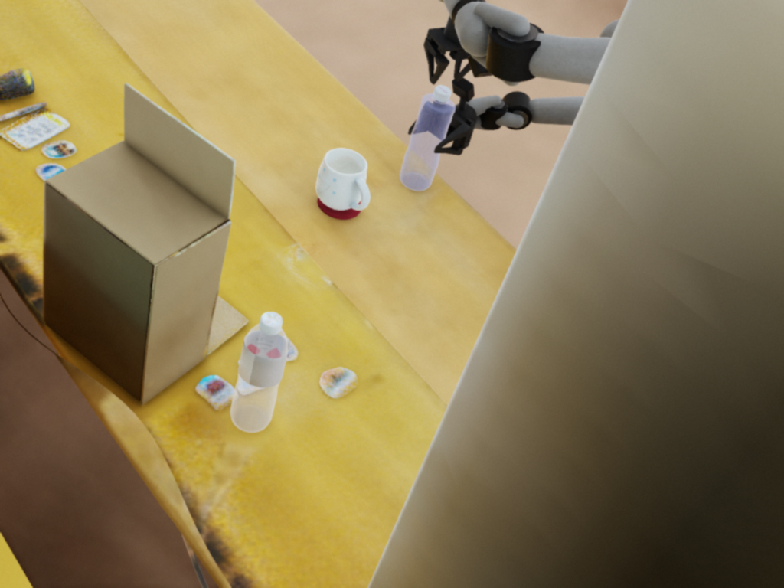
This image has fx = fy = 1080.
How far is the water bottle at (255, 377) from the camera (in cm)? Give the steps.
Actual span: about 6.2 cm
Opposite edges: (238, 374), (279, 383)
Span in the image = sqrt((279 - 238)^2 + (383 - 374)^2) = 42 px
Depth = focal length * actual span / span in the image = 1080 * 6.2 / 42 = 159.4 cm
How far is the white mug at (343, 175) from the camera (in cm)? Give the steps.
Actual span: about 12.2 cm
Opposite edges: (343, 147), (343, 210)
Span in the image = 210 - 147 = 63 px
Depth = focal length * actual span / span in the image = 1080 * 12.2 / 63 = 209.1 cm
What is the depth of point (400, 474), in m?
1.66
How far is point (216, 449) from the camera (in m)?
1.62
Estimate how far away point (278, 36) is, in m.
2.52
